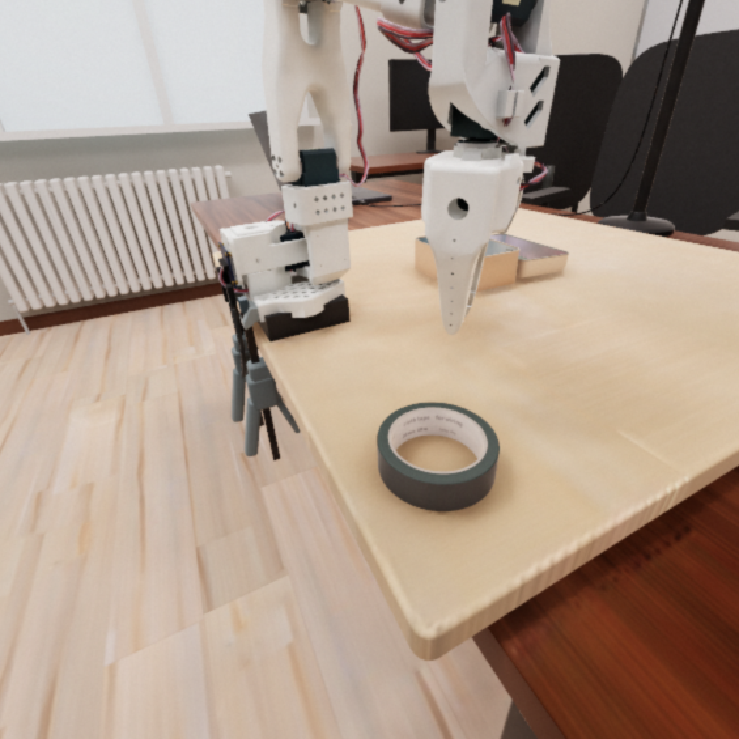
Measured in 3D, the distance from the spot at pixel column 464, row 529 to the spot at pixel column 573, row 604 is 5.3 centimeters.
Measured in 3D, the distance from the spot at pixel column 725, row 481 to the spot at pixel column 243, row 502 is 114.7 centimeters.
Measured in 3D, the distance from the spot at pixel column 675, row 178 to the spot at pixel column 614, row 161 is 20.6 centimeters.
Measured from the camera, the spot at pixel column 725, row 481 sits behind the spot at pixel column 464, row 529 by 4.0 centimeters.
